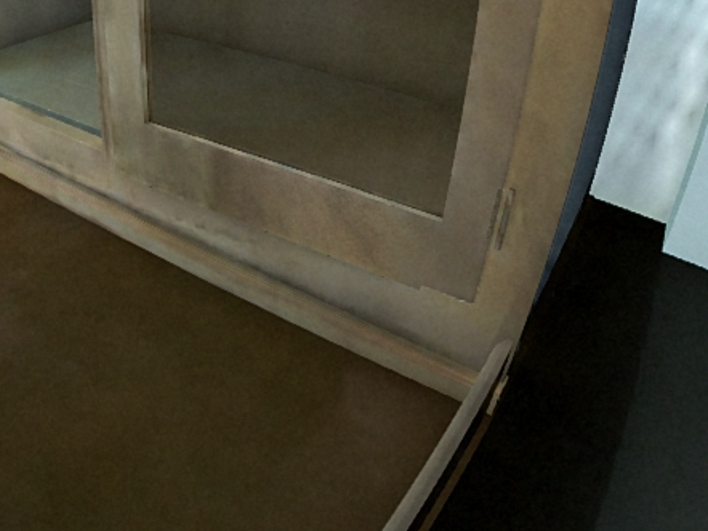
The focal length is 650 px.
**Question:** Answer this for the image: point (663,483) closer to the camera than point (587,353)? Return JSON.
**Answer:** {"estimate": true}

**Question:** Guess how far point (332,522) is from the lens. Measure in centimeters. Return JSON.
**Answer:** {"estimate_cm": 54}

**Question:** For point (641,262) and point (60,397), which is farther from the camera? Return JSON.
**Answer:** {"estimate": "point (641,262)"}

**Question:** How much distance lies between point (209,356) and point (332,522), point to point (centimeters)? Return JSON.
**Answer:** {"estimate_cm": 24}

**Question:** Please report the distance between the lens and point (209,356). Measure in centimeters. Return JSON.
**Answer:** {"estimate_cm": 69}

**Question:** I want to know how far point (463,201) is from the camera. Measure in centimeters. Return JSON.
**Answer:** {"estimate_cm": 58}

